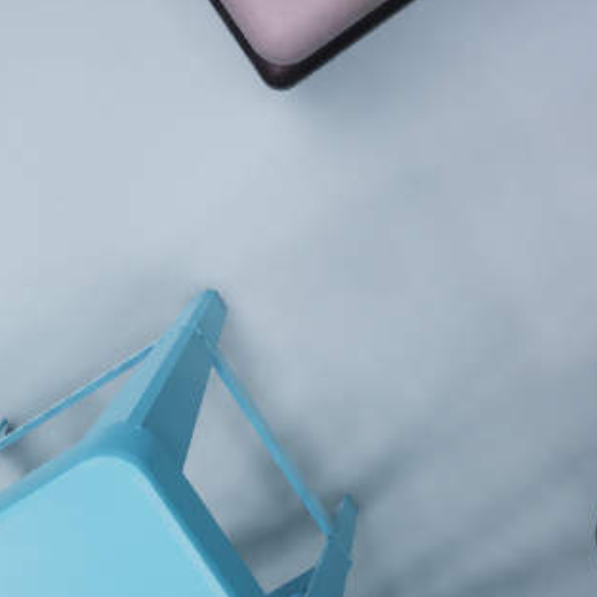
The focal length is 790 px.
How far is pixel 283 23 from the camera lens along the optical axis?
0.748 meters

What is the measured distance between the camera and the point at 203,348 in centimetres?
80.8

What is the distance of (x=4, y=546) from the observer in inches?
21.37

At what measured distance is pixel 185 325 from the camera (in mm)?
823

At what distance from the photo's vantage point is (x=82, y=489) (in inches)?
21.16

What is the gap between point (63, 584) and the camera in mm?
546

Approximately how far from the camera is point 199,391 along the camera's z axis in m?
0.728

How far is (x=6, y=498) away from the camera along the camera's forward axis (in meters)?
0.556
